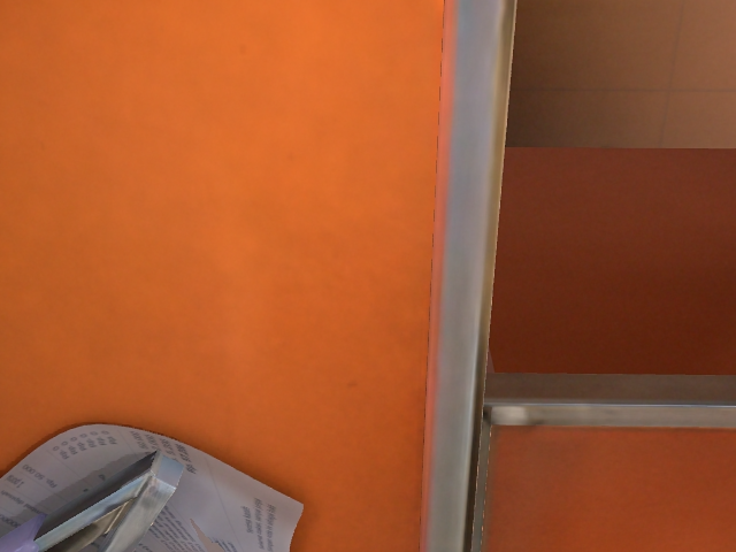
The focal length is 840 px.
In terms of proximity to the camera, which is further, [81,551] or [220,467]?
[81,551]

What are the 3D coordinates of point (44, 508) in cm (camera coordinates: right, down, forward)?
(-13.5, 9.7, 34.9)

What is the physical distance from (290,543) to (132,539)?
6.5 cm

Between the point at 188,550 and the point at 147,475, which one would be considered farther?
the point at 188,550

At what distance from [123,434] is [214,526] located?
5.8 cm

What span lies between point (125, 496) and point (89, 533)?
2.6 centimetres

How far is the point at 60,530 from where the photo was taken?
1.090 ft

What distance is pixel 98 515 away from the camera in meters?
0.330

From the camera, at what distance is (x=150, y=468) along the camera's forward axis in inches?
12.72

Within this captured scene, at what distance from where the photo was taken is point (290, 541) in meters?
0.355

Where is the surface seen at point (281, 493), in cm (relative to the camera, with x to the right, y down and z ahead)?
(-3.6, 8.9, 34.3)

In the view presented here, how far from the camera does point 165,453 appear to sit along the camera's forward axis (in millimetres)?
335

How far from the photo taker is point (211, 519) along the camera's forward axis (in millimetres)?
350

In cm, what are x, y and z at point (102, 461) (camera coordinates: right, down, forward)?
(-10.7, 7.5, 33.7)

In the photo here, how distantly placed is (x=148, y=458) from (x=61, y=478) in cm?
4.0

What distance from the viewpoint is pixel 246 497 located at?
0.344 m

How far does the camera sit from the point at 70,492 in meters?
0.345

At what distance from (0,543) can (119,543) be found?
5.5 centimetres

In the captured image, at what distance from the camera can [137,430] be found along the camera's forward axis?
1.082 feet

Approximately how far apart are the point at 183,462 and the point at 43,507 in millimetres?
66

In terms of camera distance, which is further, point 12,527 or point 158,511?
point 12,527
